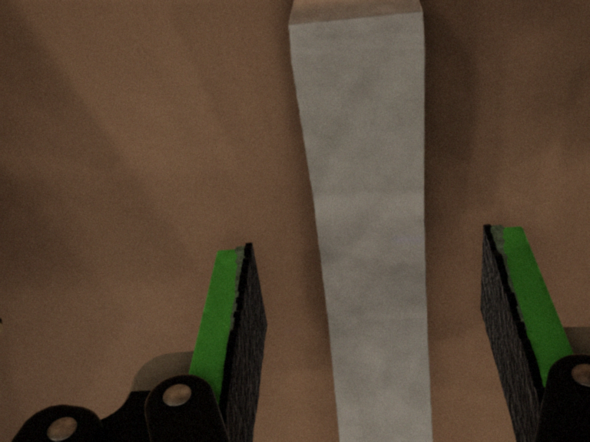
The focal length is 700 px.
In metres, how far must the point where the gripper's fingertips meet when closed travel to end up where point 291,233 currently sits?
0.033

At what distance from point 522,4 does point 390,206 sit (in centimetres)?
5.2

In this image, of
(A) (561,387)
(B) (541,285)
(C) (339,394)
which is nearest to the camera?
(A) (561,387)

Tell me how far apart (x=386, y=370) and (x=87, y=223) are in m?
0.088

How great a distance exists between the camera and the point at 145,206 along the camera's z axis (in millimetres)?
186

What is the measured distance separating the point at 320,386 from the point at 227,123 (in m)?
0.092

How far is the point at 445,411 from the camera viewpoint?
0.221m

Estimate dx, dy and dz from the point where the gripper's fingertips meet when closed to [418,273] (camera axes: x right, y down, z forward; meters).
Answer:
(0.011, 0.000, 0.000)

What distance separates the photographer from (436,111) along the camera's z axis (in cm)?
16.6

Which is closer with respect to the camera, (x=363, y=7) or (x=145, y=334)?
(x=363, y=7)

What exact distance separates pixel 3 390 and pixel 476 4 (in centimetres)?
18.5

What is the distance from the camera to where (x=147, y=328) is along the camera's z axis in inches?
8.24

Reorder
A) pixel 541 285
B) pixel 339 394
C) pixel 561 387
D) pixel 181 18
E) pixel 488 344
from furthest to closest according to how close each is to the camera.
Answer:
1. pixel 488 344
2. pixel 339 394
3. pixel 181 18
4. pixel 541 285
5. pixel 561 387

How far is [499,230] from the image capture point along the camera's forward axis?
14.9cm

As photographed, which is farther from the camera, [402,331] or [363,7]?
[402,331]

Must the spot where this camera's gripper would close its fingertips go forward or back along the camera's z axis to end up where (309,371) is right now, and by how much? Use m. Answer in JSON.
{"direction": "forward", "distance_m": 0.053}

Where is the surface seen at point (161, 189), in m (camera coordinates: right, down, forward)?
(-0.035, -0.008, 0.182)

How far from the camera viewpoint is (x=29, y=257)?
0.197 metres

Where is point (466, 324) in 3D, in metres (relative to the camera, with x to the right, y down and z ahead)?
(0.049, 0.030, 0.201)

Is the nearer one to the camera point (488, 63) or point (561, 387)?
point (561, 387)

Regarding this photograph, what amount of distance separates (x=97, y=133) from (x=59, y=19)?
29mm

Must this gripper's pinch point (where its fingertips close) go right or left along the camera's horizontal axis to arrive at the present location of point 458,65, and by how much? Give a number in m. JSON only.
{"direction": "right", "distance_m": 0.020}

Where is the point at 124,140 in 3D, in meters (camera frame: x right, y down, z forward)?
(-0.043, -0.020, 0.175)

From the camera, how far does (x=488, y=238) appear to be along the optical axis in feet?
0.483

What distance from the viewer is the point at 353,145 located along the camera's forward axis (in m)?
0.141

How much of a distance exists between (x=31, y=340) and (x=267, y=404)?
7.6cm

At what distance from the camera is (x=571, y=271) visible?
0.620ft
